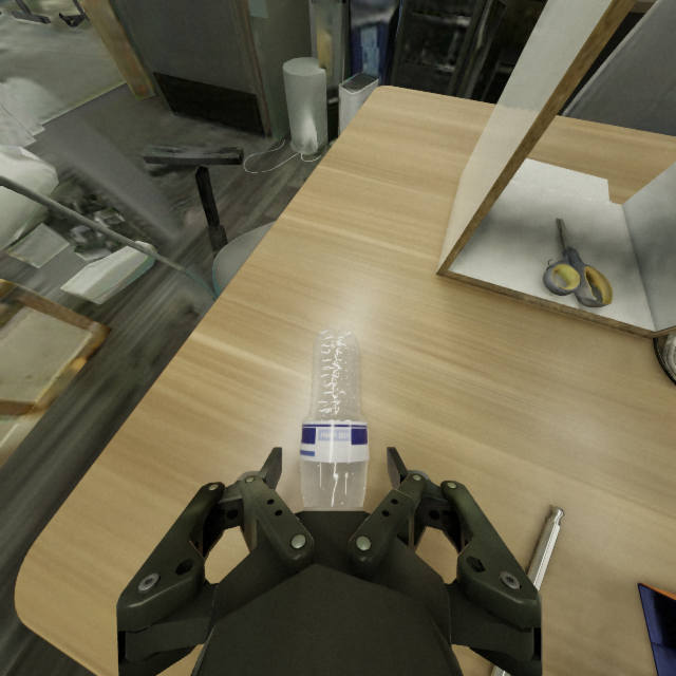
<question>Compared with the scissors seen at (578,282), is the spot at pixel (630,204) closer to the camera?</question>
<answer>no</answer>
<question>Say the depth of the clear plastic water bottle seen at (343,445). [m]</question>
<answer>0.181m, roughly.</answer>
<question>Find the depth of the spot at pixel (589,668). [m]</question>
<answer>Its depth is about 0.176m.</answer>
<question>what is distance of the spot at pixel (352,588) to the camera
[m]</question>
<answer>It's roughly 0.053m from the lens.</answer>
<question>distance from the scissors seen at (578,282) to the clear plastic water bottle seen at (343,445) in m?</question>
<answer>Around 0.400m.</answer>
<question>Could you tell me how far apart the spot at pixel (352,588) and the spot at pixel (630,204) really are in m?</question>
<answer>About 0.705m apart.</answer>
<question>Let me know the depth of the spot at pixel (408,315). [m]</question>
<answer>Approximately 0.313m.</answer>
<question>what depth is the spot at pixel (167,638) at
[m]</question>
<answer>0.069m from the camera.</answer>
